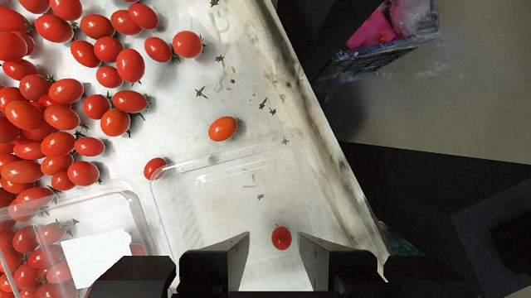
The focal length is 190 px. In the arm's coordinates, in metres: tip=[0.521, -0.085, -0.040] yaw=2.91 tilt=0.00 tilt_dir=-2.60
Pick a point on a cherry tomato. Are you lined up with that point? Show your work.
Cherry tomato: at (221, 133)
Spot straight below the gripper: (271, 210)
Offset right in the image ≈ -0.057 m
Offset up in the image ≈ 0.098 m
Image right, in the arm's axes = (cos(yaw), sin(yaw)) = (cos(2.91), sin(2.91)) = (-0.973, 0.230)
Image up, in the arm's axes = (-sin(yaw), cos(yaw)) = (-0.230, -0.973)
Move = offset right * image right + offset up * image up = -0.057 * (-0.973, 0.230) + 0.098 * (-0.230, -0.973) = (0.033, -0.108) m
Target = tip + move = (0.521, -0.085) + (0.033, -0.108) = (0.554, -0.193) m
Length of the move = sqrt(0.033^2 + (-0.108)^2) = 0.113 m
Lined up (within 0.02 m)? 0.113 >= 0.02, so no
